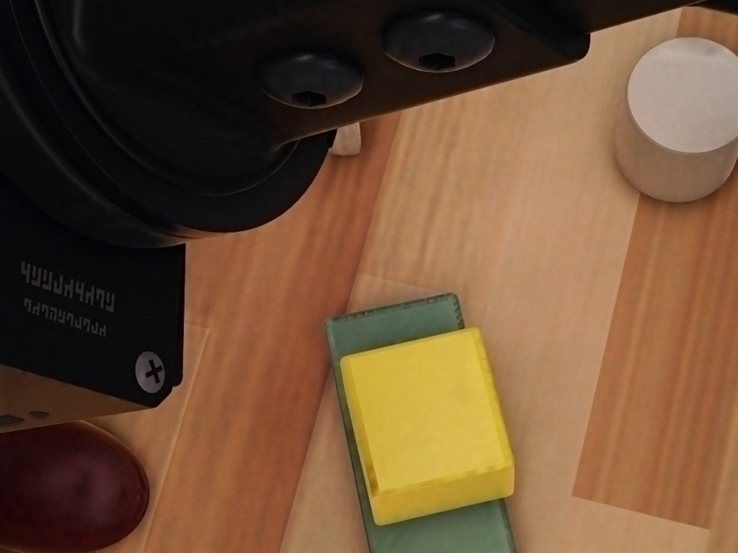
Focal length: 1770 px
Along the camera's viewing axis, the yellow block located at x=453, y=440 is 33.9 cm out.
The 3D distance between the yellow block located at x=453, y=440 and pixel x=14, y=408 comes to 18.4 cm.
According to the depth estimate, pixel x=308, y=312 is 41.0 cm from the camera.
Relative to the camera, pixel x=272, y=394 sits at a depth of 40.4 cm.
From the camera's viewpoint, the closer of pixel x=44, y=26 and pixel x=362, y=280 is pixel x=44, y=26.
